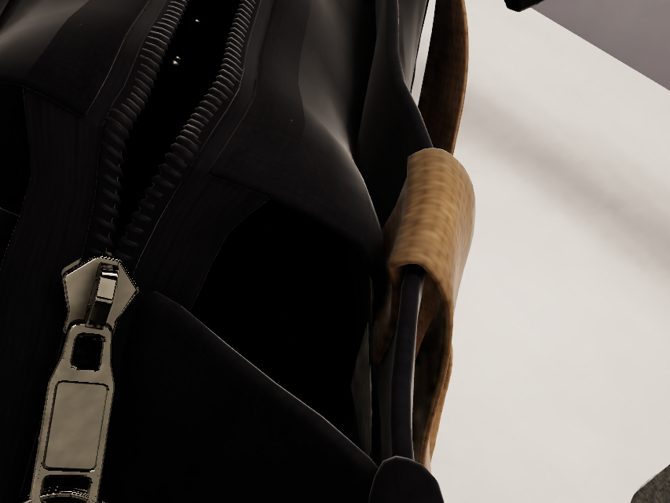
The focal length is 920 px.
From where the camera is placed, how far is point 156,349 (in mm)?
122

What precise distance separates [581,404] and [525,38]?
34.9 cm

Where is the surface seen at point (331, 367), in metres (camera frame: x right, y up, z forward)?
(-0.001, -0.045, 0.361)

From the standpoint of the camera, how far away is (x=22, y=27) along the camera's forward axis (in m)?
0.136

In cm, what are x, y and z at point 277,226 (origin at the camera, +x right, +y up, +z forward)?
(-2.4, 1.0, 37.8)

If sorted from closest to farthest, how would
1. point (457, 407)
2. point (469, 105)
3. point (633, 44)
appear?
point (457, 407) < point (469, 105) < point (633, 44)

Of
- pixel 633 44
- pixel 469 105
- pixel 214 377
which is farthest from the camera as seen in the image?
pixel 633 44

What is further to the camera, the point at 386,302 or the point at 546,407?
the point at 546,407

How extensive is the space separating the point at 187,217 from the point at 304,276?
0.270 m

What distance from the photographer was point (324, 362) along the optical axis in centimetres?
36.1

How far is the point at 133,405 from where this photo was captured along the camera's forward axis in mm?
126

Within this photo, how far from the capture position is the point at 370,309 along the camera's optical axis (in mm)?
156

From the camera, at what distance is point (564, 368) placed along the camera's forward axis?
0.432m

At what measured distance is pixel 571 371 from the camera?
433 mm

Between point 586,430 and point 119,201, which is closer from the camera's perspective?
point 119,201

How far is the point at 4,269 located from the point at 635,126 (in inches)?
23.73

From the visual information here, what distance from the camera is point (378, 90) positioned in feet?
0.554

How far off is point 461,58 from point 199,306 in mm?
162

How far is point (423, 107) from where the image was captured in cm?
25.7

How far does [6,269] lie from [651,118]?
2.074ft

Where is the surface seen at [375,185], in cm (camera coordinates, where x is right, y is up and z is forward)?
(0.7, 1.1, 15.9)
